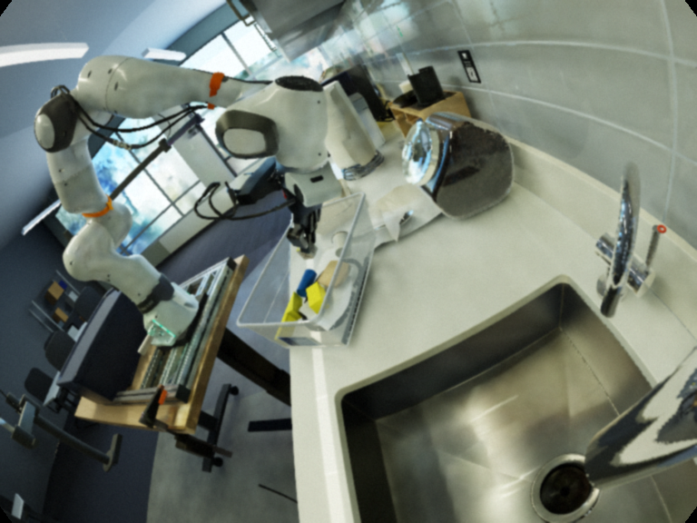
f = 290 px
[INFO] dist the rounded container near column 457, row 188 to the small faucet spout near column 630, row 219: 378 millimeters
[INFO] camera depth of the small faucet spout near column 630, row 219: 141 millimeters
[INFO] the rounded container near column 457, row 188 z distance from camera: 504 millimeters
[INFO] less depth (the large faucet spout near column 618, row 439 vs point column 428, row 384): the large faucet spout near column 618, row 439
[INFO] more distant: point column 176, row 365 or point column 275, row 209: point column 176, row 365
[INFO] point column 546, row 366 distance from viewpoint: 425 millimeters
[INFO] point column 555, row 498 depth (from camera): 273 millimeters
